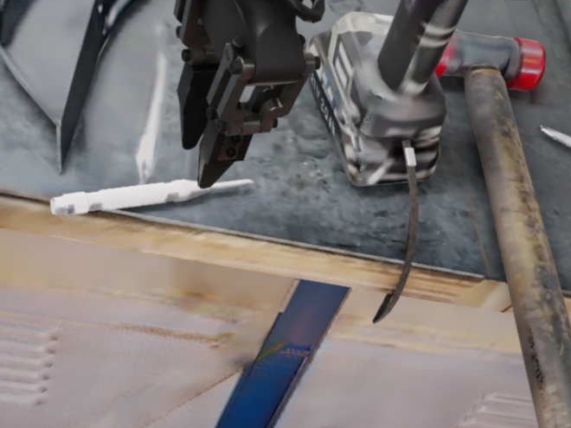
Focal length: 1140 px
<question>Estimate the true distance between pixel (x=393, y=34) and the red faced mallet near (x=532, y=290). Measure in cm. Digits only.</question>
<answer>17.7</answer>
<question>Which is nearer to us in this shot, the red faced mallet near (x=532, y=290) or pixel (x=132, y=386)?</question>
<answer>red faced mallet near (x=532, y=290)</answer>
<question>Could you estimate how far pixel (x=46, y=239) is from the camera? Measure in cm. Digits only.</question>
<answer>78.6</answer>
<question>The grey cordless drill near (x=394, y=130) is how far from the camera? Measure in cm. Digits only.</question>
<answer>70.9</answer>
